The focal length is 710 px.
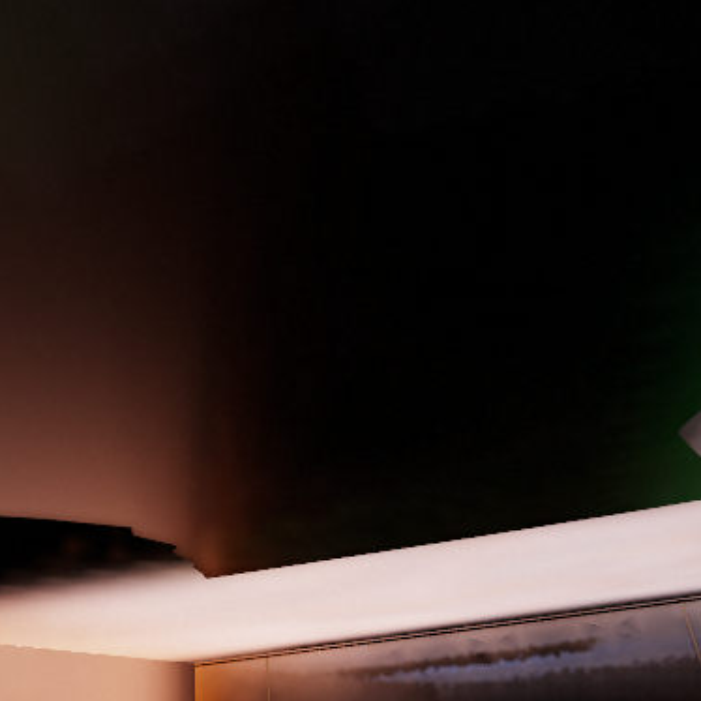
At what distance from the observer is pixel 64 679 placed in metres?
0.799

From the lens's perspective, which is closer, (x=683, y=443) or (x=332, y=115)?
(x=332, y=115)

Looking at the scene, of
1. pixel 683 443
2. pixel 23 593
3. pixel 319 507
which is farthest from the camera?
pixel 23 593

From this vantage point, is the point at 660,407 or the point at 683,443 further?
the point at 683,443

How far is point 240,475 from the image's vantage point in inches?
12.62

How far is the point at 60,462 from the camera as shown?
11.01 inches

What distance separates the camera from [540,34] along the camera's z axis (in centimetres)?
12.4

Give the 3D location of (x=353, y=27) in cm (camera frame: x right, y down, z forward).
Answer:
(0.0, -5.4, 11.7)

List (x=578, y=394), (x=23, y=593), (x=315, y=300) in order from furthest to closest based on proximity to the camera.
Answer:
(x=23, y=593)
(x=578, y=394)
(x=315, y=300)

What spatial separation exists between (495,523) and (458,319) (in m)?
0.285

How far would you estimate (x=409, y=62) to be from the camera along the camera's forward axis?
0.410 ft

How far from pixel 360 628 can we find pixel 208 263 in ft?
2.798

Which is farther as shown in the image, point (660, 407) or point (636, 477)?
point (636, 477)

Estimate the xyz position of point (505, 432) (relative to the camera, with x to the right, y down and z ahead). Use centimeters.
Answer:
(6.6, 3.5, 31.0)

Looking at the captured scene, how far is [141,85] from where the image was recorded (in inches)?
4.78

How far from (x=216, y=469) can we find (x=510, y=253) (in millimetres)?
178

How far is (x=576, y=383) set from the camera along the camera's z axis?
0.270m

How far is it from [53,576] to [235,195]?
0.400 metres

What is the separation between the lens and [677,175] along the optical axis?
0.540 ft

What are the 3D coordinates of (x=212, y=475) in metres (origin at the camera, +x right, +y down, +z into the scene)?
(-0.062, 0.055, 0.316)

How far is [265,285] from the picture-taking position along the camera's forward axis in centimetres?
18.4

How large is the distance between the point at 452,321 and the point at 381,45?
106mm

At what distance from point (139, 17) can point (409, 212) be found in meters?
0.075
